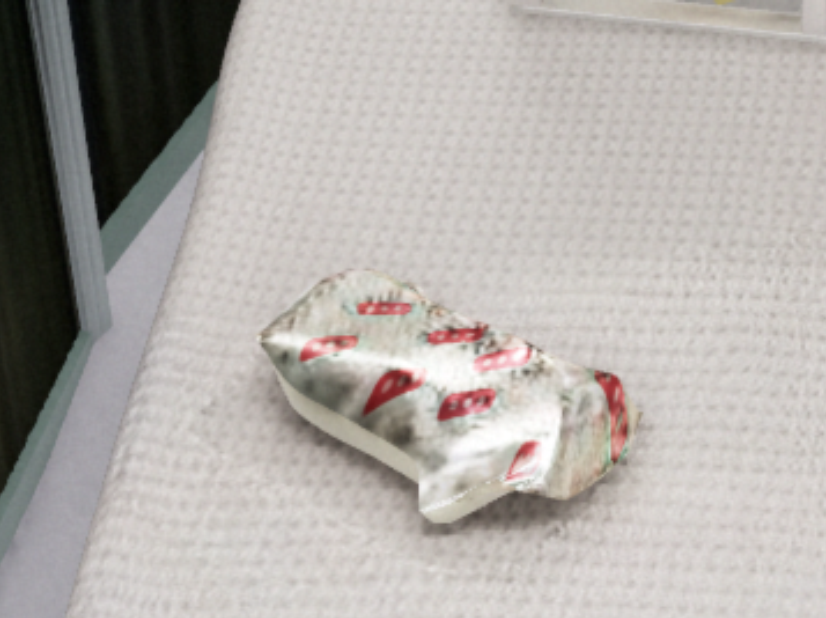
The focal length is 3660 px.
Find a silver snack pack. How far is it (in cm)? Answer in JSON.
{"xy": [410, 366], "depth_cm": 147.3}
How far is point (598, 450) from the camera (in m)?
1.472
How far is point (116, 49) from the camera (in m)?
2.551
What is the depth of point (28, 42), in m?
2.428
